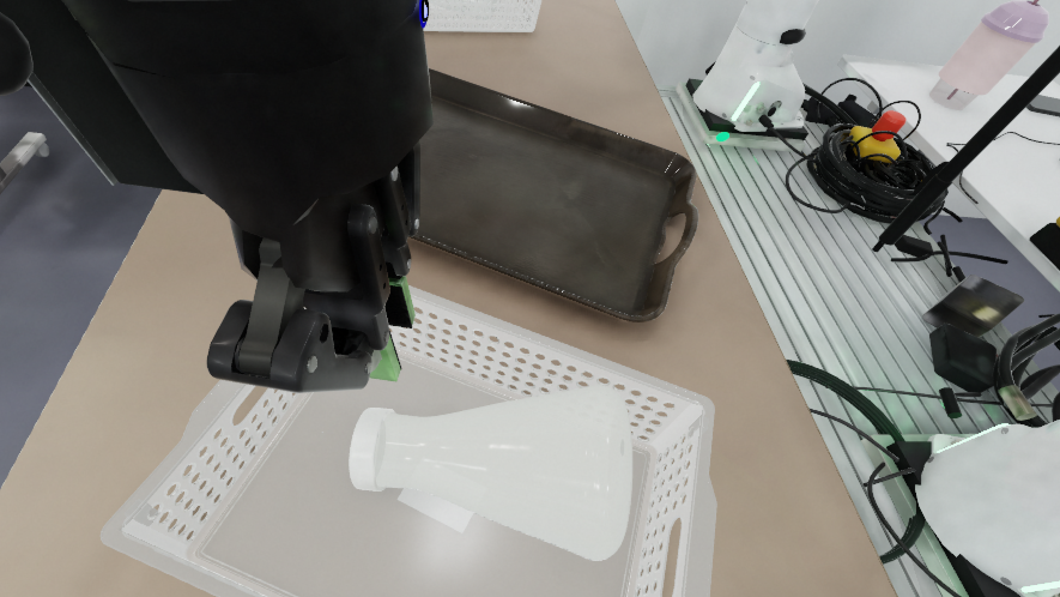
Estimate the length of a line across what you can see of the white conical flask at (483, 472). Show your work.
Physical span: about 15.3 cm
Edge pixels: (375, 472), (632, 472)
Apparent span = 632 - 375 = 257 px
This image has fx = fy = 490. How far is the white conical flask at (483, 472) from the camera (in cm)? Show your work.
Depth = focal length * physical span / apparent span = 490 * 15.3 / 257 = 29.2 cm
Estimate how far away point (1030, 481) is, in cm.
44.3
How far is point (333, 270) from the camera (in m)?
0.15
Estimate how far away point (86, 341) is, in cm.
37.7
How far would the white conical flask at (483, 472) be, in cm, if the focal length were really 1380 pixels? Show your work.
Depth = focal length * physical span / apparent span = 1380 * 15.3 / 257 = 82.2 cm
